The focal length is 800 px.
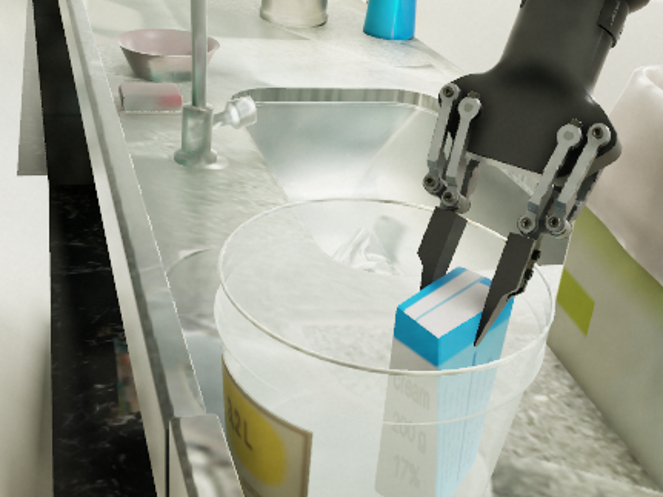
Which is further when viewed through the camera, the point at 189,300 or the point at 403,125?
the point at 403,125

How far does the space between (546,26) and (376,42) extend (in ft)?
3.537

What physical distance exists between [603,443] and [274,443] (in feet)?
0.832

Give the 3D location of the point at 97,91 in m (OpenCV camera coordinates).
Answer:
(-0.239, -0.160, 0.827)

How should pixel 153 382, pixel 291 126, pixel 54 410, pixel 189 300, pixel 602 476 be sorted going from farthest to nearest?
pixel 54 410
pixel 291 126
pixel 189 300
pixel 602 476
pixel 153 382

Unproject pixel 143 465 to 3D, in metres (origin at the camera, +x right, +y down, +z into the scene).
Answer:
(-0.387, 0.447, 1.642)

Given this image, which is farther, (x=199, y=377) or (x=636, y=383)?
(x=199, y=377)

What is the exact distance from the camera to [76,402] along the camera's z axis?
1.787 m

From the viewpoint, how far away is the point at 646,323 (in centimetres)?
49.8

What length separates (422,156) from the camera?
1215mm

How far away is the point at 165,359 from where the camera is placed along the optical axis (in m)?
0.446

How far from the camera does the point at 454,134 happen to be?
40.8 cm

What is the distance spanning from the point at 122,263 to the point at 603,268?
0.334m

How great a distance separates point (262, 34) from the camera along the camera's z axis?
139.3cm

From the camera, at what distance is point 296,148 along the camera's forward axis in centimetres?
118.4

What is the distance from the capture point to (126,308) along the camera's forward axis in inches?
22.01

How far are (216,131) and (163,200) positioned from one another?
0.666 ft
